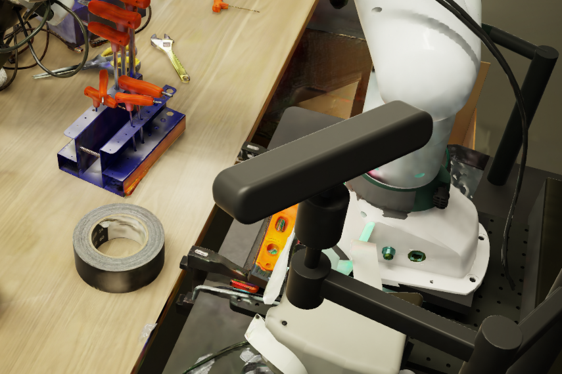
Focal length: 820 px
the duct tape roll, width
(Unit: m) -> 0.12 m
For this image, determine the depth of the short orange hex keys at x=125, y=81. (Unit: m) -> 1.23 m
